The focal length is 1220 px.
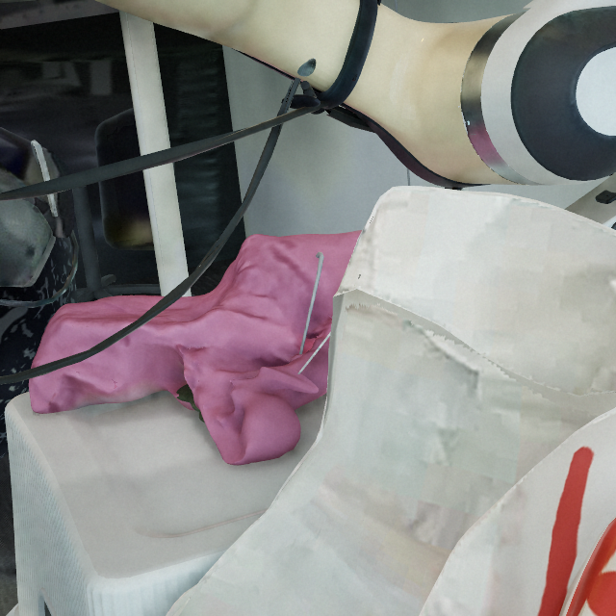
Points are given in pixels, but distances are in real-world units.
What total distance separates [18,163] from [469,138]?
43.1 centimetres

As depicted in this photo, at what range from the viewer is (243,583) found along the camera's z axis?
1.940ft

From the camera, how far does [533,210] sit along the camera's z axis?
0.555m

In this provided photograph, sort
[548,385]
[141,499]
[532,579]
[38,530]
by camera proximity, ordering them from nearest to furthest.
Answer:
[532,579] < [548,385] < [141,499] < [38,530]

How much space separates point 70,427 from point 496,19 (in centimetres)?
35.2

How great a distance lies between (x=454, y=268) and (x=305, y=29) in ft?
0.597

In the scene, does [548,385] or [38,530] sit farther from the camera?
[38,530]

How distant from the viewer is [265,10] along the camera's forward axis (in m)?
0.613

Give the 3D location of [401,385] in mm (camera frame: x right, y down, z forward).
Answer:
(49, 40, 629)

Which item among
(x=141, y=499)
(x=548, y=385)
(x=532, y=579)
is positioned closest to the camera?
(x=532, y=579)

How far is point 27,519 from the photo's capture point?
2.550 ft

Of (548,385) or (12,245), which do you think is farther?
(12,245)

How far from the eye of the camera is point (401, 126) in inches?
28.03

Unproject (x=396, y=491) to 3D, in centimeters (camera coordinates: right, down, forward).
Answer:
(4.5, 9.4, 62.5)

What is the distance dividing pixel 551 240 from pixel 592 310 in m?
0.037

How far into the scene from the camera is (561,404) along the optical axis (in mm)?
607

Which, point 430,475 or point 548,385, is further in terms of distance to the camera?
point 430,475

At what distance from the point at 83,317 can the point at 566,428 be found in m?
0.322

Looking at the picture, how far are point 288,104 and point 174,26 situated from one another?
106 millimetres

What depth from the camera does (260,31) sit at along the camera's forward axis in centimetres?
63.4

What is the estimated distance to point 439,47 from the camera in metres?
0.694

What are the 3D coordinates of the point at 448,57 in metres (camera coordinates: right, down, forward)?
(0.078, -0.140, 0.677)

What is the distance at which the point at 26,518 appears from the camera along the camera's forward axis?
78.2 cm
